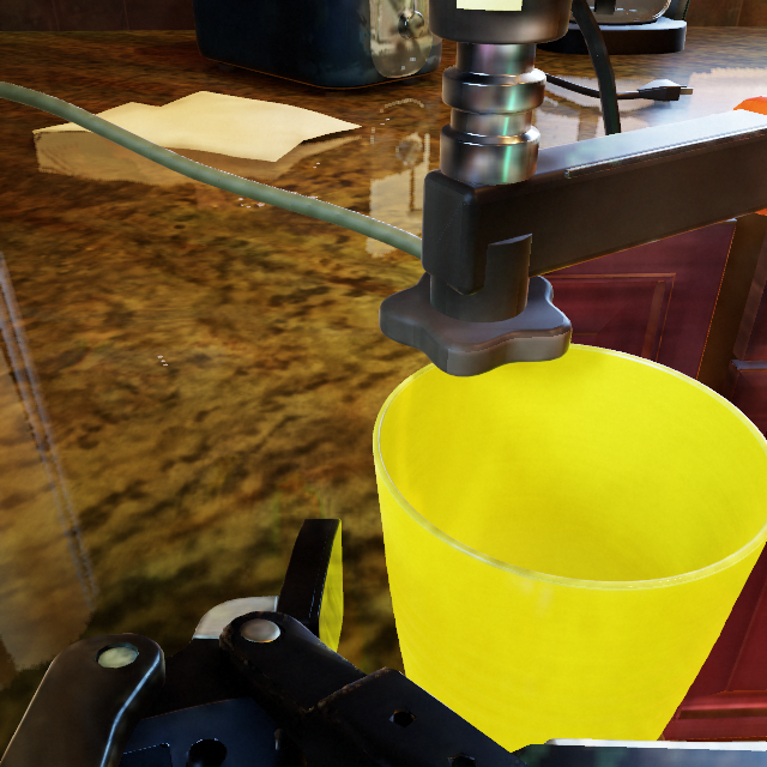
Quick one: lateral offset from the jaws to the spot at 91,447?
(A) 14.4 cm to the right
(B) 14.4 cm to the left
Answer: (B) 14.4 cm to the left
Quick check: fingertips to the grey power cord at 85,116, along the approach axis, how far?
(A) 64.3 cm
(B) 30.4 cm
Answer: (B) 30.4 cm
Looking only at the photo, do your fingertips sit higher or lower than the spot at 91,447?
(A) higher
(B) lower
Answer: (B) lower
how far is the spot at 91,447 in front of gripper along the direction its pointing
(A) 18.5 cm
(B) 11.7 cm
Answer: (B) 11.7 cm
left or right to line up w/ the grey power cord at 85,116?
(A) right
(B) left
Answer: (B) left
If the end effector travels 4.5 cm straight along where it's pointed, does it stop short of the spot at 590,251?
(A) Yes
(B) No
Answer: (B) No
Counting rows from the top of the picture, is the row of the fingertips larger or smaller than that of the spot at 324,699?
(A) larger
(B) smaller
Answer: (B) smaller
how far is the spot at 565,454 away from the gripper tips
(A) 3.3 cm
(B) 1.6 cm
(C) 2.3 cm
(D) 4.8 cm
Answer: (A) 3.3 cm
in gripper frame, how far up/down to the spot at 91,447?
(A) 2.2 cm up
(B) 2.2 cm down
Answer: (B) 2.2 cm down
